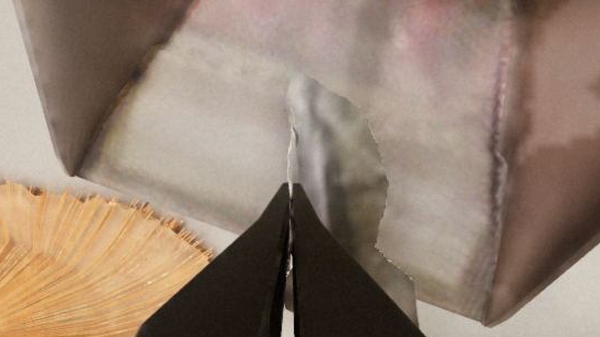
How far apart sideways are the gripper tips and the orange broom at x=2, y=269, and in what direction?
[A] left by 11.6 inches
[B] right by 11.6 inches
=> [A]
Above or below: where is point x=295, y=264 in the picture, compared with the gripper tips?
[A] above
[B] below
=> [B]
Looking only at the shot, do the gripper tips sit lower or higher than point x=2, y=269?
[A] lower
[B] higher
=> [B]
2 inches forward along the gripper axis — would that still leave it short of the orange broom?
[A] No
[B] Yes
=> [B]
